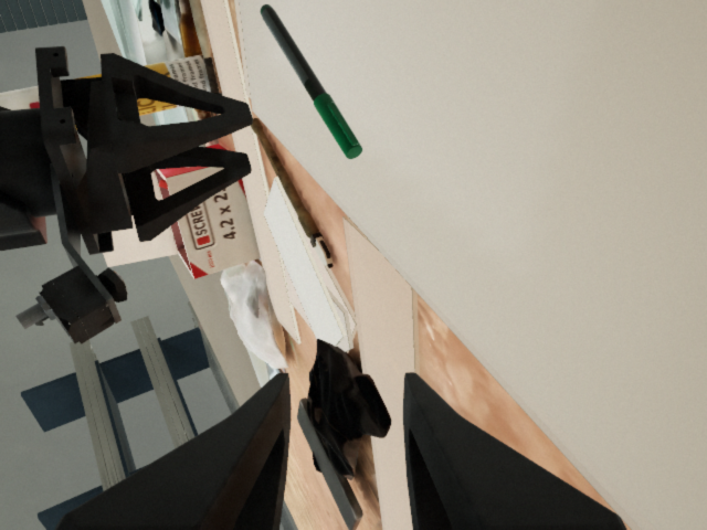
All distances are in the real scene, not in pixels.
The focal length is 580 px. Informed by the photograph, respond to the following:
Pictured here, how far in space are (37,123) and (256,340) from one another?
1.500 feet

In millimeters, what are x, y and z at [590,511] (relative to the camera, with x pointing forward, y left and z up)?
(76, -31, -33)

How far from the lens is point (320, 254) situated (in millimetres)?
482

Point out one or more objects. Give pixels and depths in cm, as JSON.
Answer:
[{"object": "clear plastic bag", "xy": [254, 316], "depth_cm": 70.5}, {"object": "marker pen", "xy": [306, 71], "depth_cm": 36.7}, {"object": "glass cutter", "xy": [315, 232], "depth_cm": 48.7}, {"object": "green pen cap", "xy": [347, 136], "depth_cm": 34.1}]

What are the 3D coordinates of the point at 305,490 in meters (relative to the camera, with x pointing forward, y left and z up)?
(0.979, 0.082, -0.384)

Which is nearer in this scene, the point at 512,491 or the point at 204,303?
the point at 512,491

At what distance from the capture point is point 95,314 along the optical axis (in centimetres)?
26.4

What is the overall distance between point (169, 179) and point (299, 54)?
30.1cm

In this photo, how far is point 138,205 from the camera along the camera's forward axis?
0.334m

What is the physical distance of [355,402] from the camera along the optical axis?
18.97 inches

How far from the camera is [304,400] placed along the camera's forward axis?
0.639m

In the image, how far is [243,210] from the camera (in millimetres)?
677

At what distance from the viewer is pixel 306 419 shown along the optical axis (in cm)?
64.1

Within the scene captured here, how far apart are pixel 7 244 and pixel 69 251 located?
0.226 ft

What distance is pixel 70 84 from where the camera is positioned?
1.014 ft

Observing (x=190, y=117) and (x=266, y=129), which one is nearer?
(x=266, y=129)

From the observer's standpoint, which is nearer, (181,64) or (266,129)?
(266,129)

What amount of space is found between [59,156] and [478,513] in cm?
25.9
